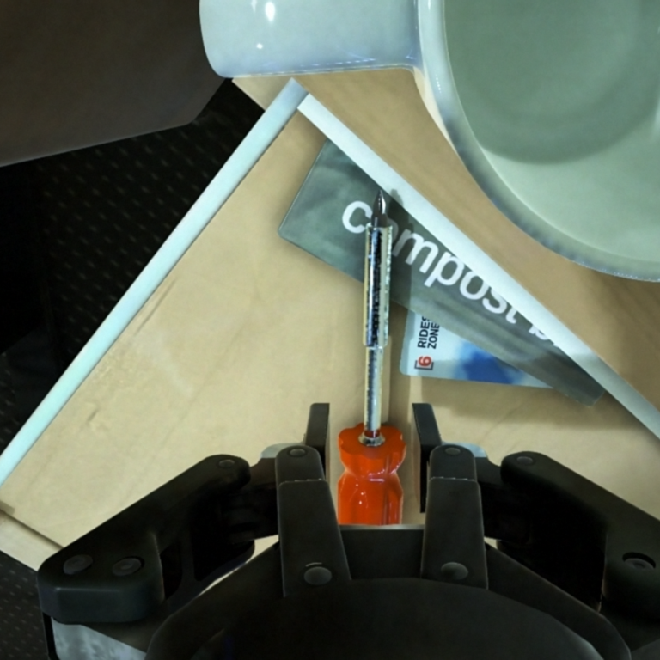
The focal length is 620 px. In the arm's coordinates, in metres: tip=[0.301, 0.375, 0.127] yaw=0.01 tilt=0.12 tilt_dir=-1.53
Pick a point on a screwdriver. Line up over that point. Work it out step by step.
Screwdriver: at (370, 469)
Spot straight below the gripper: (368, 383)
Error right in the picture ~ 0.001 m
Error up in the picture ~ -0.033 m
Picture right, in the arm's axes = (cos(yaw), sin(yaw)) = (cos(0.01), sin(0.01)) = (1.000, 0.010)
Picture up, in the arm's axes = (-sin(yaw), cos(yaw)) = (-0.010, 1.000)
Move = error right * picture right + error up * picture up = 0.001 * (1.000, 0.010) + (-0.033) * (-0.010, 1.000) = (0.001, -0.033) m
Target = tip + move = (0.301, 0.375) + (0.001, -0.033) = (0.302, 0.342) m
Length of the move = sqrt(0.001**2 + (-0.033)**2) = 0.033 m
Lined up to begin with (within 0.02 m)? 0.033 >= 0.02, so no
